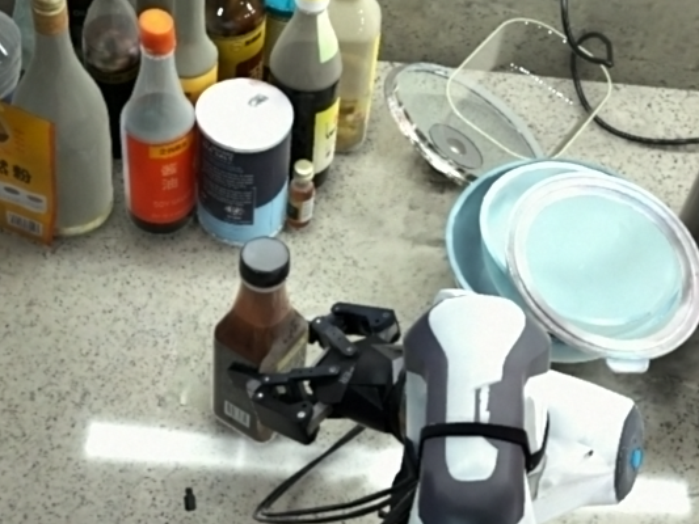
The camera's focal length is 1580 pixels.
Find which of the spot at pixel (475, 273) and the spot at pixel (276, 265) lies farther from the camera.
spot at pixel (475, 273)
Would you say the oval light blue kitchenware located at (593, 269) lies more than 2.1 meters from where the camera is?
no
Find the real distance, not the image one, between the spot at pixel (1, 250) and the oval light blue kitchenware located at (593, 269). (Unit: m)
0.55
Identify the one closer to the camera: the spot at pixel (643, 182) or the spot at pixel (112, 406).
spot at pixel (112, 406)
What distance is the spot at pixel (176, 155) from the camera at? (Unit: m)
1.43
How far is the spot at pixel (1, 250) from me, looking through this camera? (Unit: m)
1.49
